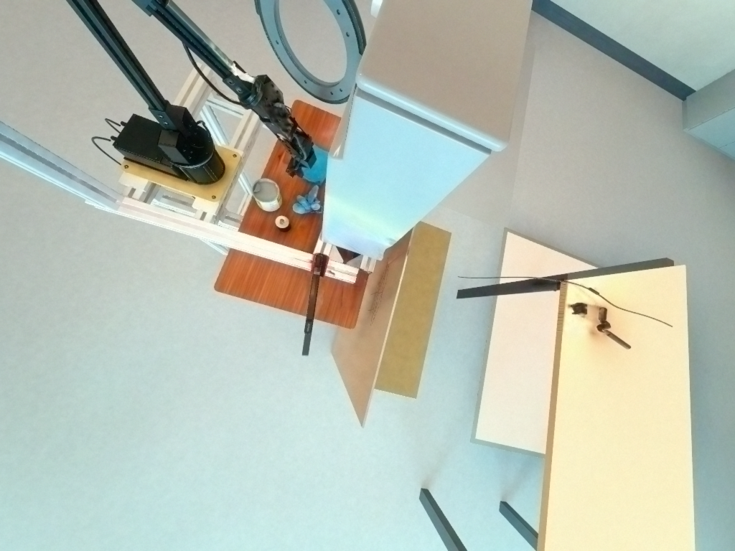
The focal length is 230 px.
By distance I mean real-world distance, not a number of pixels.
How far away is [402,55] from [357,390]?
589 millimetres

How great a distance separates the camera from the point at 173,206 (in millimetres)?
594

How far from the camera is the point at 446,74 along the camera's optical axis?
0.198 metres

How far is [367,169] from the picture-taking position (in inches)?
10.70

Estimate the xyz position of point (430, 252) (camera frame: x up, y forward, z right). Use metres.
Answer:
(0.086, 0.882, 0.240)

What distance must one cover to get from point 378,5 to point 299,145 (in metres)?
0.239

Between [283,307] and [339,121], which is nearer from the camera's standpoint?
[283,307]

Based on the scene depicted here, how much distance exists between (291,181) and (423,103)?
54.7 centimetres

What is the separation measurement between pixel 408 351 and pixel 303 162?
0.657 meters

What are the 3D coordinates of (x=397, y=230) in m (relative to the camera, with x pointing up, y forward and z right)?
(0.080, 0.413, 0.053)

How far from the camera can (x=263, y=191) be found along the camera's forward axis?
584 millimetres

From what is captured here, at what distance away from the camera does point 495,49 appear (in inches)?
8.50

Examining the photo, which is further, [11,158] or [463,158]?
[11,158]

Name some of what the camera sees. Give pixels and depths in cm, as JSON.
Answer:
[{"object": "grey washing machine", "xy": [398, 100], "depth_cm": 18.6}, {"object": "blue plush toy", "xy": [311, 199], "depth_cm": 61.4}]

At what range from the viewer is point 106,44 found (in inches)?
11.65

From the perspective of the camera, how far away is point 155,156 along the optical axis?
0.491 metres

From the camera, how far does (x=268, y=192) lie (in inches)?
23.11

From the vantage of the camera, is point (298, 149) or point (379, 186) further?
point (298, 149)
